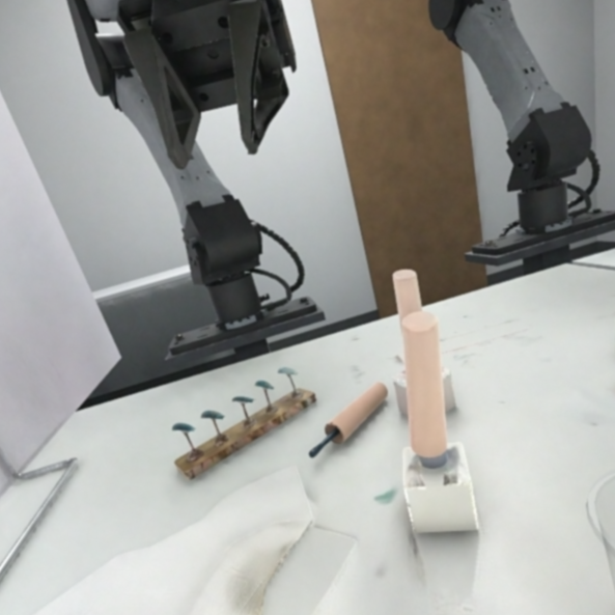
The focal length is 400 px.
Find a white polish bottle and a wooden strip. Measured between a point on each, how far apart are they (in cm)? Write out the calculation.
White polish bottle: pixel (438, 492), depth ≈ 16.8 cm
Wooden strip: pixel (289, 401), depth ≈ 31.8 cm
Gap in the image plane ≈ 7.5 cm
Depth gap = 31.8 - 16.8 = 15.0 cm
Total distance = √(gap in the image plane² + depth gap²) = √(7.5² + 15.0²) = 16.8 cm
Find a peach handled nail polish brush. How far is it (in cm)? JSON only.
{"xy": [356, 416], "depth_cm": 26.4}
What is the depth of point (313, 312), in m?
0.529
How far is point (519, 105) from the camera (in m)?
0.531
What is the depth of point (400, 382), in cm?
26.0
